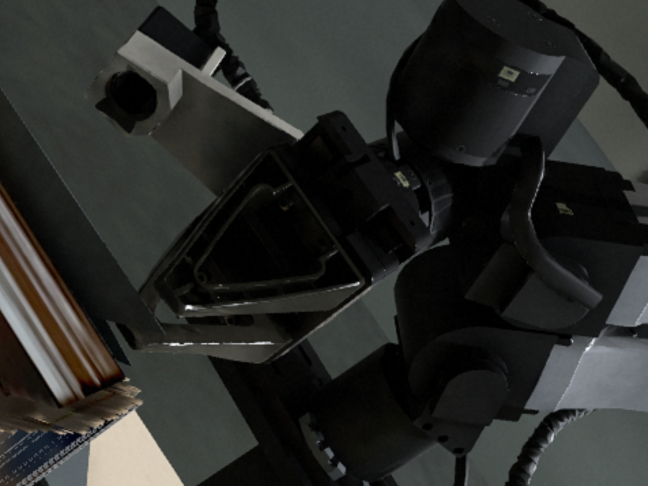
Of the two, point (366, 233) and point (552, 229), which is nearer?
point (366, 233)

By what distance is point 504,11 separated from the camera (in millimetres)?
437

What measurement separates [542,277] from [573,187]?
6.4cm

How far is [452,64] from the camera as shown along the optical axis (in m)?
0.423

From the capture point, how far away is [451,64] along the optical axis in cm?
42.4

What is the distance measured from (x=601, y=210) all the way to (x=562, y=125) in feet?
0.202

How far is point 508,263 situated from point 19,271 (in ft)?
0.745

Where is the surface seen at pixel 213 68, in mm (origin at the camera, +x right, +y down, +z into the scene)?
(-45, -71, 411)

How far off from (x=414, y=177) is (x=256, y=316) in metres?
0.100

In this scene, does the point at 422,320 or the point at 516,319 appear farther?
the point at 422,320

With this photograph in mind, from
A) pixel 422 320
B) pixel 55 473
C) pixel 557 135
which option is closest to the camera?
pixel 55 473

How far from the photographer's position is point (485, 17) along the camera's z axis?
0.421m

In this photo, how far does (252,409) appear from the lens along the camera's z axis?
0.565 m

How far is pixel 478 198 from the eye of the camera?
493 millimetres

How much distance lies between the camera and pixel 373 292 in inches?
84.93

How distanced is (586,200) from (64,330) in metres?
0.271

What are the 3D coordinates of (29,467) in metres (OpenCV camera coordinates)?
(-0.092, 0.071, 0.314)

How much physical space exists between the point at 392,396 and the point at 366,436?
27 mm

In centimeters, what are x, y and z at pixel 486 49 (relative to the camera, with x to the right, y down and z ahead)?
(6.5, -7.8, 41.4)

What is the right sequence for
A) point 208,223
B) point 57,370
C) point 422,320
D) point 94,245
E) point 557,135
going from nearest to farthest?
point 57,370
point 94,245
point 208,223
point 557,135
point 422,320

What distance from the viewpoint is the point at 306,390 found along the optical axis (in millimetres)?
596

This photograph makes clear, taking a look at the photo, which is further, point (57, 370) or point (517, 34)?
point (517, 34)

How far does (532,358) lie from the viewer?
512mm
